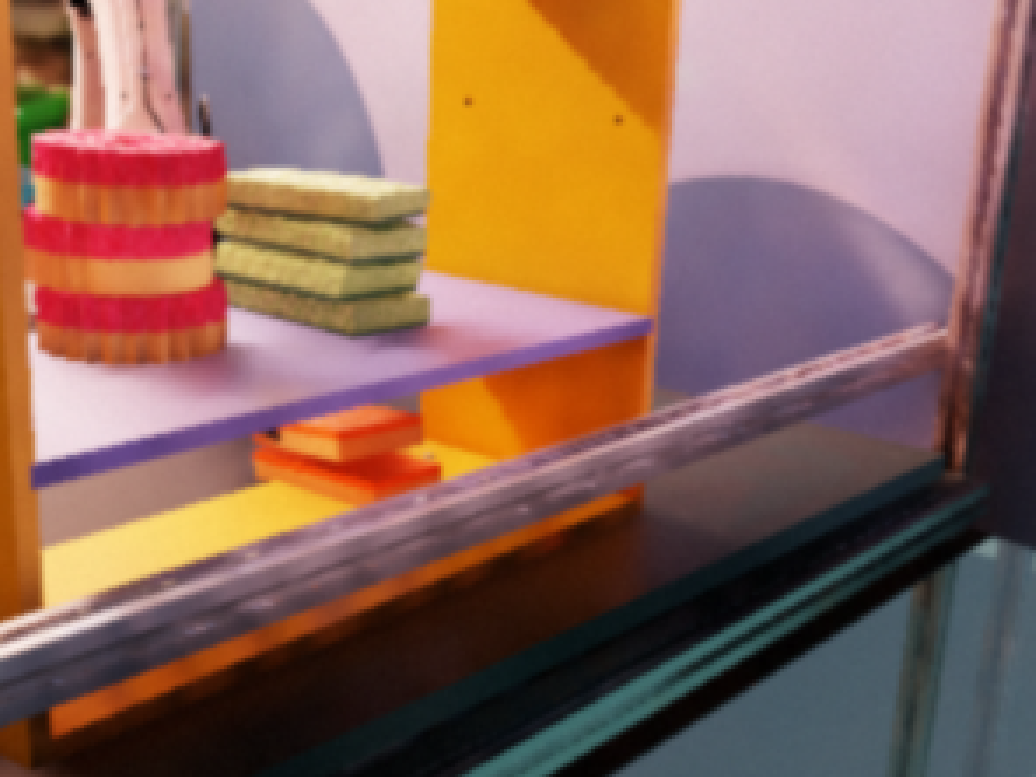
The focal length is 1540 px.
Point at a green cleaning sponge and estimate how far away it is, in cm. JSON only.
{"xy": [295, 232], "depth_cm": 92.9}
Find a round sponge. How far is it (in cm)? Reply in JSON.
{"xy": [131, 320], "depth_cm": 81.8}
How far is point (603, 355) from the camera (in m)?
1.07
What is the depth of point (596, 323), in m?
1.01
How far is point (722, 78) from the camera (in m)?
1.42
